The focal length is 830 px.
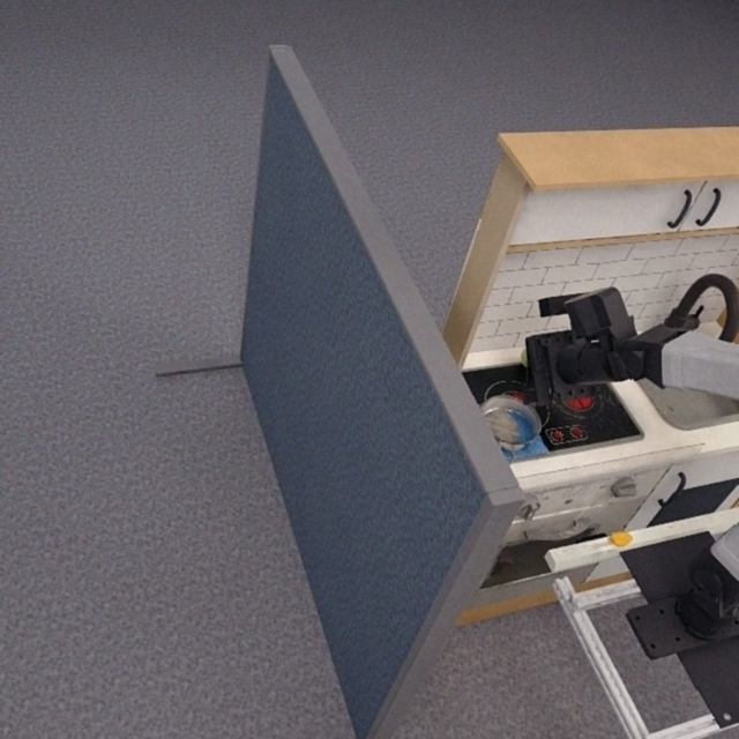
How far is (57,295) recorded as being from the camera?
7.297ft

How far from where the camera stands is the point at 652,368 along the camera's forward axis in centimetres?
99.9

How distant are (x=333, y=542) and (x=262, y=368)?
0.532 meters

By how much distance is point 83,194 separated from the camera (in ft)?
8.286

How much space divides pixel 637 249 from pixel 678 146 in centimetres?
24.0

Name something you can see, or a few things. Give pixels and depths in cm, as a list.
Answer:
- silver metal saucepan (507, 428): 130.7 cm

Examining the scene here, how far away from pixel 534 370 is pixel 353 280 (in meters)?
0.308

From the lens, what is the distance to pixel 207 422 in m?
2.027

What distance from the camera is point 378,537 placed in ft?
4.308

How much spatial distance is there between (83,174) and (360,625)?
1.782 m

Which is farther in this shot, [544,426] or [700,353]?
[544,426]

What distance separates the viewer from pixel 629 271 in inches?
55.13

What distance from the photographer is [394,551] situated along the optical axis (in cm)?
125.1

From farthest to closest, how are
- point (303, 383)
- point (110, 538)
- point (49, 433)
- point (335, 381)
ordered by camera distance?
point (49, 433) → point (110, 538) → point (303, 383) → point (335, 381)

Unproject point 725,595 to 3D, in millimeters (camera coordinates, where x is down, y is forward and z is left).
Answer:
(282, 1034, -445)

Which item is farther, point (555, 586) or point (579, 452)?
point (579, 452)

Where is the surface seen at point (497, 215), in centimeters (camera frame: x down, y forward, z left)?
(-21.3, 114.4, -17.6)

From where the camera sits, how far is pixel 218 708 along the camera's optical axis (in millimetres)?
1575
